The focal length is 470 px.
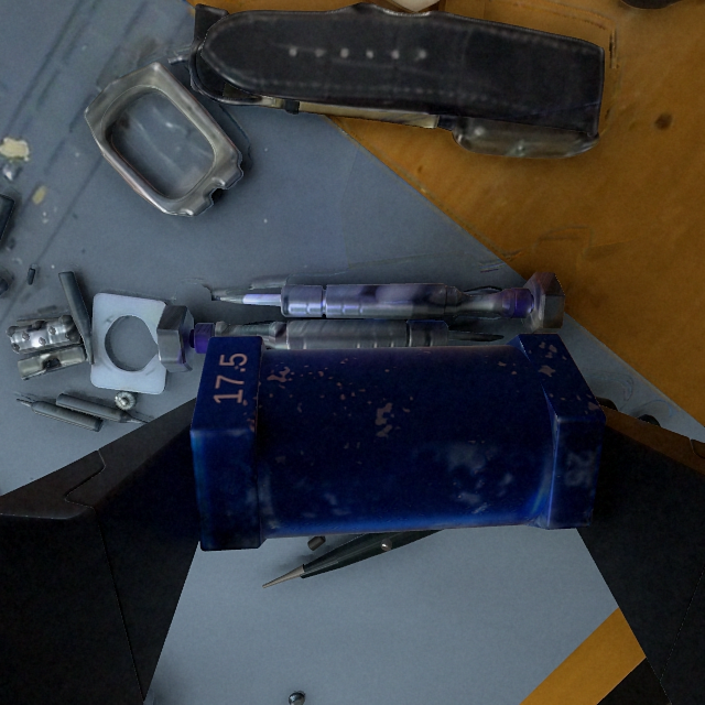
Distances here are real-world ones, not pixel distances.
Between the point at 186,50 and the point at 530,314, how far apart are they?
0.130 metres

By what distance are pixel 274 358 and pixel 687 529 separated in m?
0.071

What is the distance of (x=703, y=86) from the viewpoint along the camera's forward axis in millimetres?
148

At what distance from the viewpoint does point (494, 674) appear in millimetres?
201

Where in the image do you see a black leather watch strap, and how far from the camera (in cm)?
[393, 52], 12.7 cm

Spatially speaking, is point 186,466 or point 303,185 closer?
point 186,466

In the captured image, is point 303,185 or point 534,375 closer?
point 534,375

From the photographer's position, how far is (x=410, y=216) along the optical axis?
0.496ft

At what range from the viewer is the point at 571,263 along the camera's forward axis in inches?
6.29

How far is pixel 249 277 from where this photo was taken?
0.501ft

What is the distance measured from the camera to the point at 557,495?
0.085 m

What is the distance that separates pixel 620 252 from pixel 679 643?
12.5 centimetres

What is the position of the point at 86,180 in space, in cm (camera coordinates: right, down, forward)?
(-8.0, -5.2, 14.2)

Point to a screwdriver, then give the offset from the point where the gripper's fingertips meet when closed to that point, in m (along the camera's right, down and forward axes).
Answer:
[541,311], offset (0.053, -0.026, 0.031)

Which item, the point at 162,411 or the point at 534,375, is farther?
the point at 162,411

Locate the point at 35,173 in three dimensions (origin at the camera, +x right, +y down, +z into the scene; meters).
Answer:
(-0.095, -0.054, 0.141)

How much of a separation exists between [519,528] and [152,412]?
14.4 cm

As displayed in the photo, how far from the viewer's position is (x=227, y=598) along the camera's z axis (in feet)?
0.600

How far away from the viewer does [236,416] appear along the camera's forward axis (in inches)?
3.04
